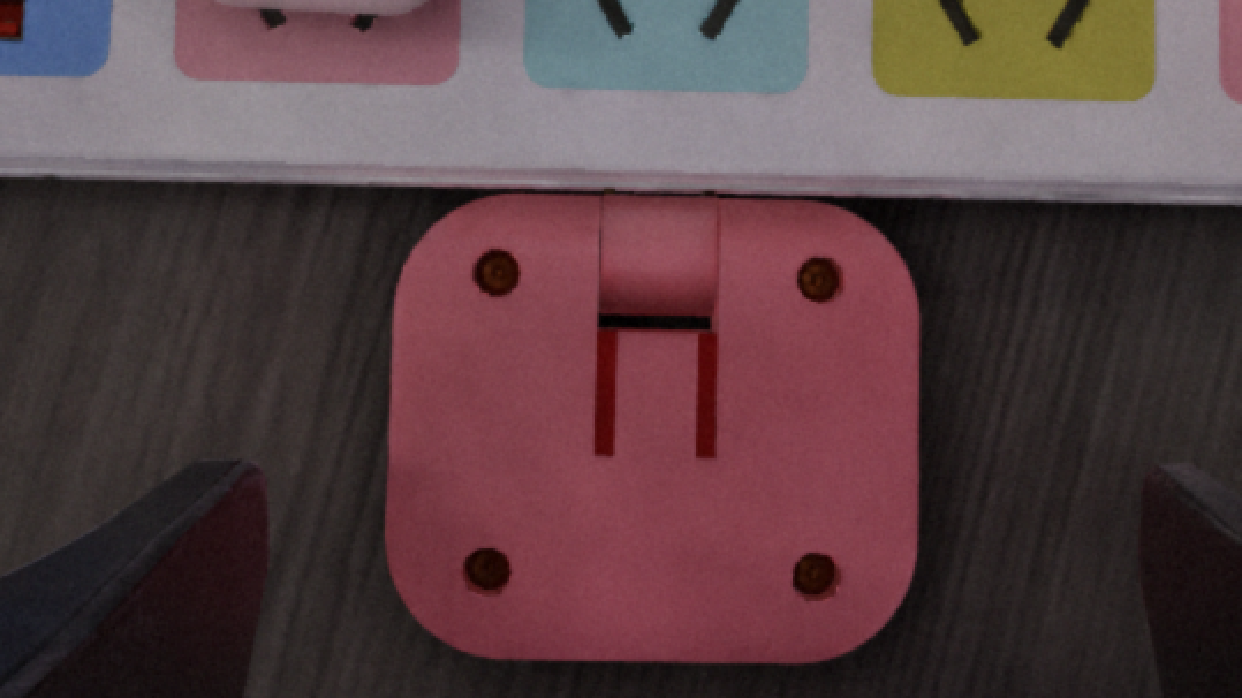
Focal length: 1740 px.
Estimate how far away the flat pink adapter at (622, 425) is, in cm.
21.4
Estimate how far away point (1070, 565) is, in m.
0.234
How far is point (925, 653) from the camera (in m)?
0.232
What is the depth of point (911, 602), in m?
0.233
